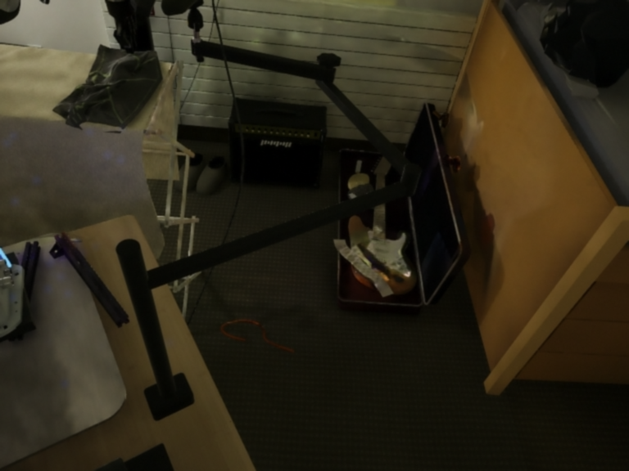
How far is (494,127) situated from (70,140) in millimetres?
1628

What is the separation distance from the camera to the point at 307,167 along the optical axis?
8.504 ft

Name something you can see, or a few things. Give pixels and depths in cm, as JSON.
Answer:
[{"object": "slipper", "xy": [218, 167], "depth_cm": 273.6}, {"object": "dark grey cloth", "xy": [106, 93], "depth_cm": 127.8}, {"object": "folding stand", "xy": [187, 153], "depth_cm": 166.4}]

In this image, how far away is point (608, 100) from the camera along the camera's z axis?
1551 mm

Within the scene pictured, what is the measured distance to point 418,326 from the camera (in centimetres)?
215.7

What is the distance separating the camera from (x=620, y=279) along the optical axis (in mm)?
1448

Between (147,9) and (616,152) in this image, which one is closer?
(147,9)

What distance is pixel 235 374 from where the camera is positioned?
192.6 cm

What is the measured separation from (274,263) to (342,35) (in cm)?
115.1

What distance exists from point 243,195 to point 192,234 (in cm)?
66.3

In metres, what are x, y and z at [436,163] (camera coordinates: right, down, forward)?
(0.570, -0.336, 2.307)

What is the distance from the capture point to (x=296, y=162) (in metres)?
2.569

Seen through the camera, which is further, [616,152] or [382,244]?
[382,244]

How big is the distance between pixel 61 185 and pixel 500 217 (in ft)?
5.180

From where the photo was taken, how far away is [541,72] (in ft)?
6.052

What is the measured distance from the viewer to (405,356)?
2.051 meters

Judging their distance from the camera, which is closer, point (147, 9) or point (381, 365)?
point (147, 9)

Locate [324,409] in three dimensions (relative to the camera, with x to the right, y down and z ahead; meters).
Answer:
(0.039, 0.659, 1.863)
